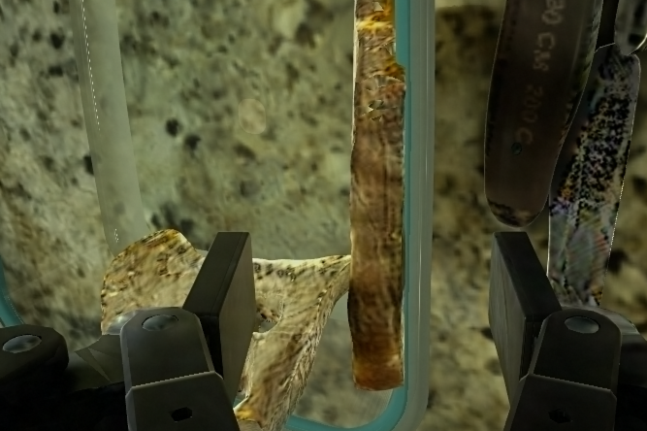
Which way should I jog the tool to line it up with point (x=461, y=419), left or right?
[A] right
[B] left
=> A
Which way should I jog the tool to line it up with point (x=611, y=246), left or right?
[A] right
[B] left
=> A
How close are the fingertips to point (x=387, y=82), distance-wise?
[A] 7 centimetres
[B] 4 centimetres
=> B
What forward distance along the approach axis separates the fingertips from point (x=611, y=246)?
[A] 3 centimetres
[B] 6 centimetres
=> B
How far is point (x=461, y=419) in front of your fingers, counting only the gripper's forward direction?
[A] 5 centimetres
[B] 12 centimetres
[C] 20 centimetres
[D] 8 centimetres
=> D
